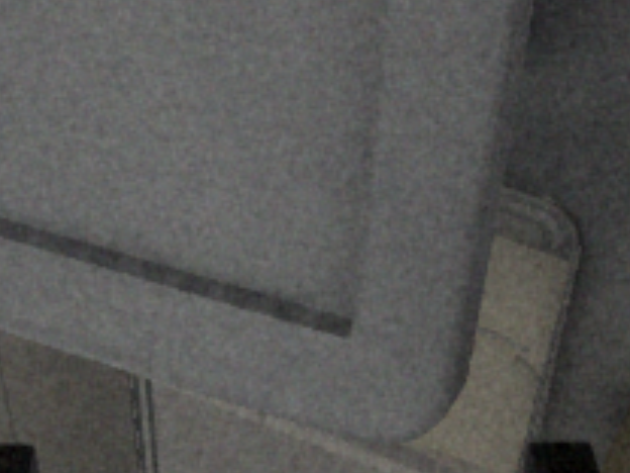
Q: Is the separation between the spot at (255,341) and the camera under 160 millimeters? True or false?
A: false
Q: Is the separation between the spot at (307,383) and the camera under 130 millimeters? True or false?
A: false
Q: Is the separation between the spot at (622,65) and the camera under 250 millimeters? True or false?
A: false
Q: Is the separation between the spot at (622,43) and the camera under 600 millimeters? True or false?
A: true
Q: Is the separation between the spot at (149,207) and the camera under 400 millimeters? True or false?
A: true
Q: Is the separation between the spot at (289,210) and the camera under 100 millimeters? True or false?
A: false
